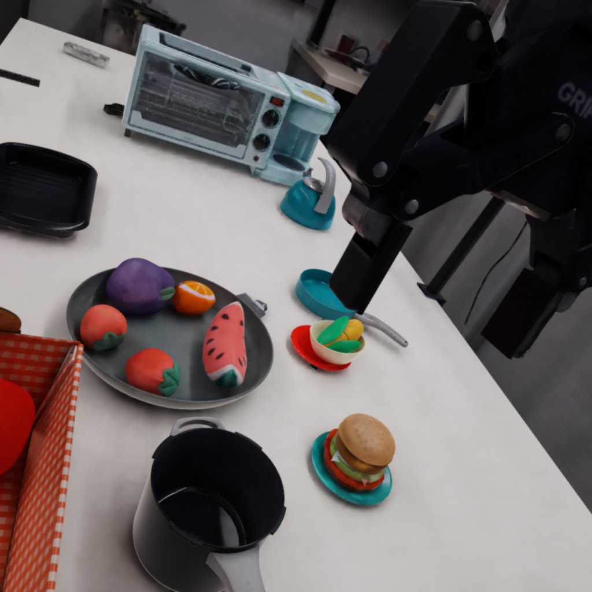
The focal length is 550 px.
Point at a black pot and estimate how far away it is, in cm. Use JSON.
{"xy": [232, 513], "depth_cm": 51.9}
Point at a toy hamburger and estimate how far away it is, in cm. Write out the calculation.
Pixel: (367, 445)
Endpoints: (343, 486), (372, 416)
Apparent span = √((372 − 343)² + (486 − 416)²) = 76 px
Physical span ≈ 8.2 cm
Distance from the camera = focal length × physical span / apparent span = 550 × 8.2 / 76 = 59.3 cm
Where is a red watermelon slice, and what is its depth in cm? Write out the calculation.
Pixel: (221, 347)
Endpoints: (202, 347), (245, 344)
Apparent span = √((245 − 202)² + (347 − 344)²) = 43 px
Physical span ≈ 5.1 cm
Distance from the camera = focal length × physical span / apparent span = 550 × 5.1 / 43 = 65.2 cm
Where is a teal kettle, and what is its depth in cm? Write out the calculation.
Pixel: (296, 199)
Endpoints: (296, 222), (335, 180)
Apparent span = √((335 − 296)² + (222 − 180)²) = 57 px
Physical span ≈ 12.0 cm
Distance from the camera = focal length × physical span / apparent span = 550 × 12.0 / 57 = 115.8 cm
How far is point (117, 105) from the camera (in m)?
1.273
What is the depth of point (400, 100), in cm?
16.4
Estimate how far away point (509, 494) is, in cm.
70.1
